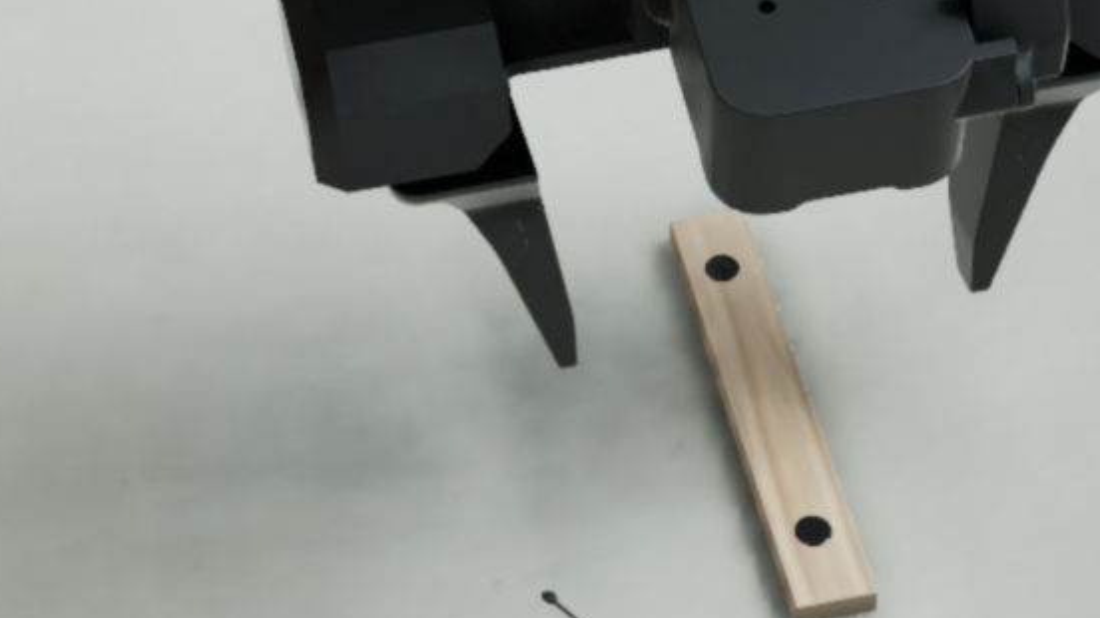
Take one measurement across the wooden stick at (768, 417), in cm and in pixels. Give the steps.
Physical size ≈ 1.9 cm
Endpoints: (731, 430), (810, 403)
Size in the image = √((810 − 731)² + (430 − 403)²) = 83 px
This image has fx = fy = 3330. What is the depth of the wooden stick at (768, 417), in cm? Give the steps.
Distance from the camera = focal length × physical size ÷ size in the image = 3330 × 1.9 ÷ 83 = 76.2 cm
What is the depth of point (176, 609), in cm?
71.9
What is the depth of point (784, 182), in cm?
60.1
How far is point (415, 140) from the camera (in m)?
0.64
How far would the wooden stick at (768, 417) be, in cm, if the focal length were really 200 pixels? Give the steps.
Distance from the camera = focal length × physical size ÷ size in the image = 200 × 1.9 ÷ 83 = 4.6 cm
